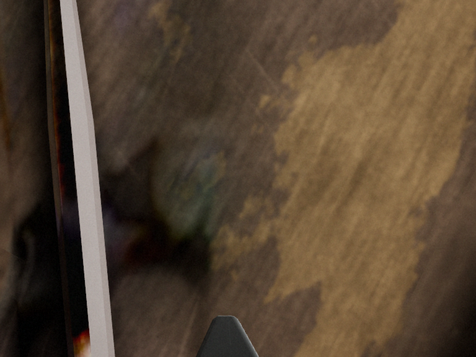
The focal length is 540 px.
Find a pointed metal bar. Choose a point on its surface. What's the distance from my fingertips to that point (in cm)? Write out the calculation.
Where the fingertips would meet: pixel (224, 339), depth ≈ 11.3 cm
Pointed metal bar: pixel (79, 289), depth ≈ 15.3 cm
Ahead = object depth − fingertip depth = 15.3 − 11.3 = 4.0 cm
Right of the fingertips ≈ -4.2 cm
Down from the fingertips ≈ -0.2 cm
Total distance = √(ahead² + right² + down²) = √(4.0² + (-4.2)² + (-0.2)²) = 5.8 cm
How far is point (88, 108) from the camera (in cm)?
16.0
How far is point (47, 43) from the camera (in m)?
0.159
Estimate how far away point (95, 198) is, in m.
0.158
